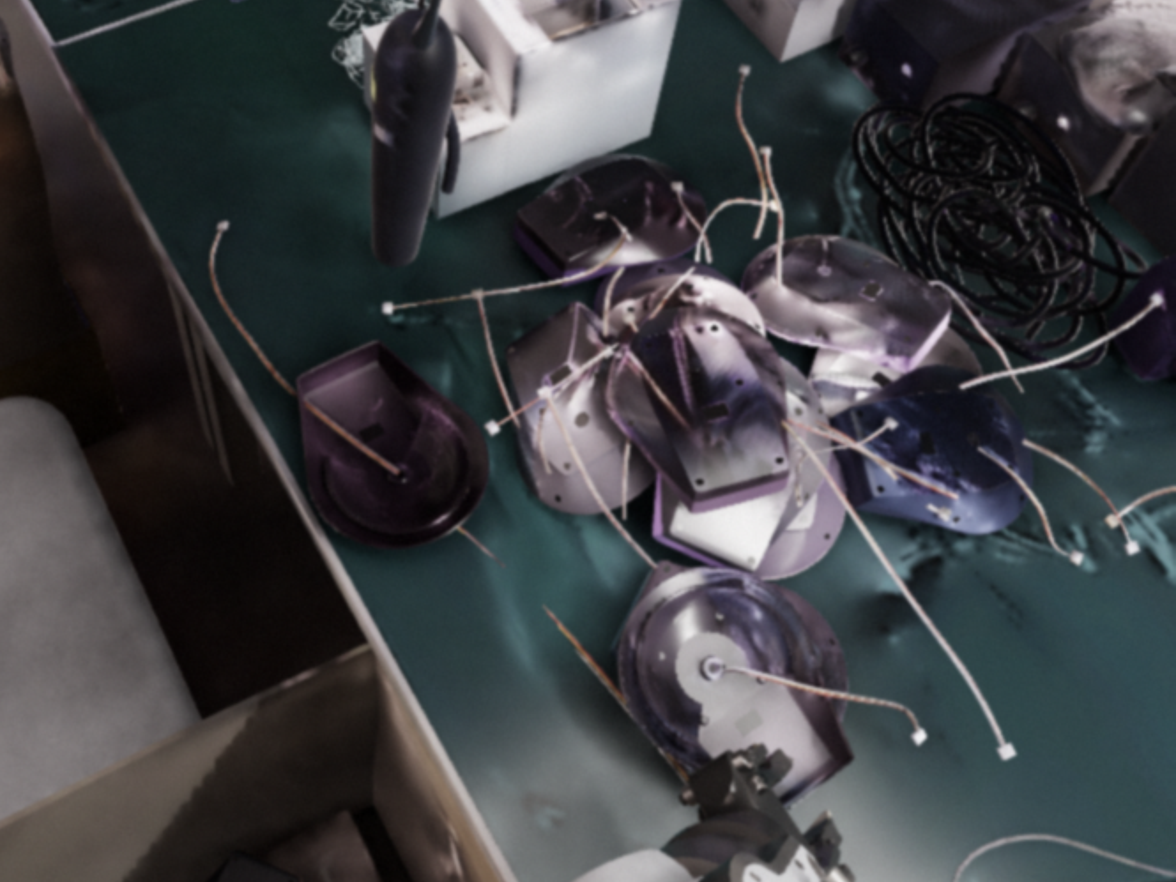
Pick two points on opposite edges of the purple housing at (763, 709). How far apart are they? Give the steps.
Physical size ≈ 14.1 cm
Edge pixels: (642, 598), (834, 774)
Apparent size = √((834 - 642)² + (774 - 598)²) = 260 px
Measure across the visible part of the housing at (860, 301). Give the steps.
Physical size ≈ 14.1 cm
Edge pixels: (746, 268), (947, 326)
Apparent size = √((947 - 746)² + (326 - 268)²) = 209 px
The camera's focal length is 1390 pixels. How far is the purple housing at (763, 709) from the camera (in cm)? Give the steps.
Depth = focal length × physical size / apparent size = 1390 × 14.1 / 260 = 75.4 cm
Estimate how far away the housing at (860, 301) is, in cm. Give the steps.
Depth = focal length × physical size / apparent size = 1390 × 14.1 / 209 = 93.8 cm
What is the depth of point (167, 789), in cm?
96.2
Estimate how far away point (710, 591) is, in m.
0.803
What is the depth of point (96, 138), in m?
1.033
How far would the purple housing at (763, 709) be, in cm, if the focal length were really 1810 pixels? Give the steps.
Depth = focal length × physical size / apparent size = 1810 × 14.1 / 260 = 98.2 cm
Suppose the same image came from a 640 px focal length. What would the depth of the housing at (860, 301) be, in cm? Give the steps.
Depth = focal length × physical size / apparent size = 640 × 14.1 / 209 = 43.2 cm
